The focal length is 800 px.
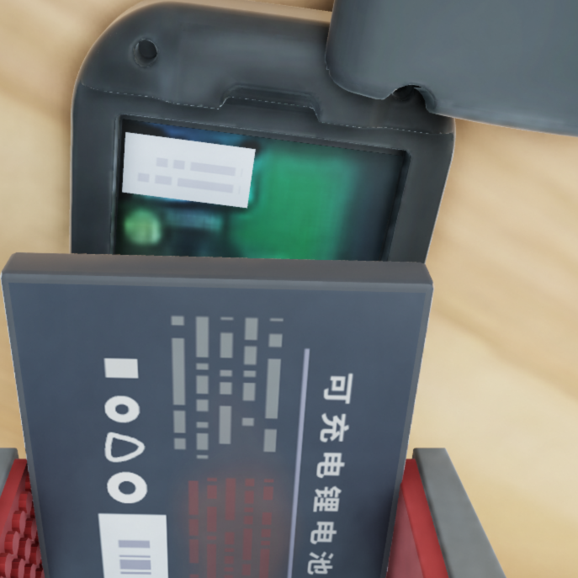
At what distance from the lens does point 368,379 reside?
0.103 m

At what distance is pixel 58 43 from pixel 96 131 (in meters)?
0.023

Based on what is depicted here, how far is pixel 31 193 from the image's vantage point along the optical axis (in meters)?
0.169

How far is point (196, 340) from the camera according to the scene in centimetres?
9.9

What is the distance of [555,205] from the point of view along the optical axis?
17.5 centimetres

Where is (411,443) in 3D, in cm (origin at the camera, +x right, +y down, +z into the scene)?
(3.1, 3.9, 20.3)

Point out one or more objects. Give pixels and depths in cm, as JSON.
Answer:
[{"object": "black battery", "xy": [139, 405], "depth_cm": 10.4}]

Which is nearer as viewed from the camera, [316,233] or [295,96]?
[295,96]

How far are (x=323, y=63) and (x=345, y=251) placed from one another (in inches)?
1.61

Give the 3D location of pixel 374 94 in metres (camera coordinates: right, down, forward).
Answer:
(0.014, -0.032, 0.134)

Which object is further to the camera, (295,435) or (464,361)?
(464,361)

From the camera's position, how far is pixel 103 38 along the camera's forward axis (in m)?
0.140

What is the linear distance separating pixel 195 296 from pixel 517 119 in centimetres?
6.9

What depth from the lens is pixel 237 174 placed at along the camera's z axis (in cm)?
15.6

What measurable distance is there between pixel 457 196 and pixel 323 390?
3.25 inches

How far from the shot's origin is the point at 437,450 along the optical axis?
0.117 metres

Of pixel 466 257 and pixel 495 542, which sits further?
pixel 495 542

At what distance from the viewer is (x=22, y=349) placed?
3.89 inches
